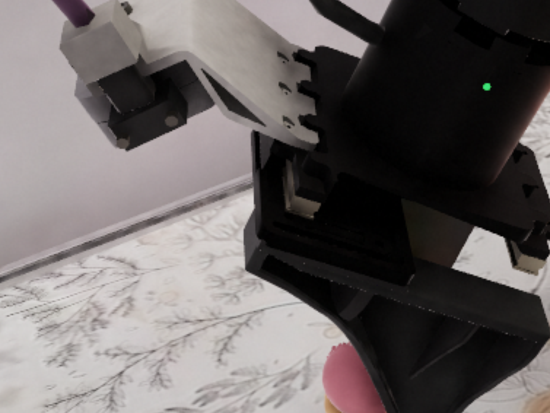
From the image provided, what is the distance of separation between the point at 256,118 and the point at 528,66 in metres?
0.083

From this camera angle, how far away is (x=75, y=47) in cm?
38.4

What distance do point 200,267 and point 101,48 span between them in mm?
310

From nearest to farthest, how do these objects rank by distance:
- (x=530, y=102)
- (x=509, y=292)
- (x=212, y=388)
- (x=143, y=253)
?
(x=530, y=102) → (x=509, y=292) → (x=212, y=388) → (x=143, y=253)

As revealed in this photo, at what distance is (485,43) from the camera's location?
0.392 meters

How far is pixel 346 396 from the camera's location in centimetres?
47.9

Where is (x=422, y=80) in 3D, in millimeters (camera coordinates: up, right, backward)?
(37, 44, -400)

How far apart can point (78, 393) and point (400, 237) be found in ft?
0.809

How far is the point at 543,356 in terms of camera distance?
594mm

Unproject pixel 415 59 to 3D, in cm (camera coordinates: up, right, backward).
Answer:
(4.4, 4.2, -39.9)

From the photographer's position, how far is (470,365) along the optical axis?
456 mm

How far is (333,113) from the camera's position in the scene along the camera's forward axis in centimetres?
42.6

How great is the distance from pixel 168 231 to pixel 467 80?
1.134 feet

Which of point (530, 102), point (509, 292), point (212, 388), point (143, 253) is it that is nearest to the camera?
point (530, 102)

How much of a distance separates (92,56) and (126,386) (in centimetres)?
26.1

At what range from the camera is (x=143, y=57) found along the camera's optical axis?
1.302ft

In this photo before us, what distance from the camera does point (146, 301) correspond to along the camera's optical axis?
667 millimetres

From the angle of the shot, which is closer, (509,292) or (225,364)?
(509,292)

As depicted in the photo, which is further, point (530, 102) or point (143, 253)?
point (143, 253)

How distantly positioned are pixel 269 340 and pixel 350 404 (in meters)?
0.153

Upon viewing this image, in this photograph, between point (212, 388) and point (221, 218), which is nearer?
point (212, 388)

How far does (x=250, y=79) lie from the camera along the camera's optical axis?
0.411 m

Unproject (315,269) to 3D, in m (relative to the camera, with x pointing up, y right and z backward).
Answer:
(-0.019, 0.012, -0.401)
